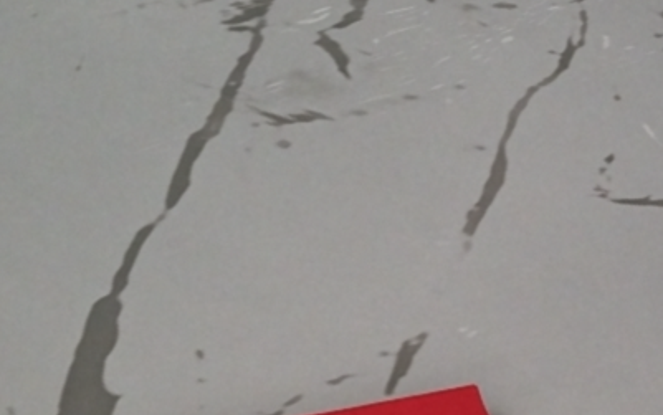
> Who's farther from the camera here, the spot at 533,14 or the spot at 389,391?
The spot at 533,14 is more distant.
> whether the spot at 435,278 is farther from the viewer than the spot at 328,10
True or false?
false
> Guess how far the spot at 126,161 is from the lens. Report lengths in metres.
Depth: 0.296 m.
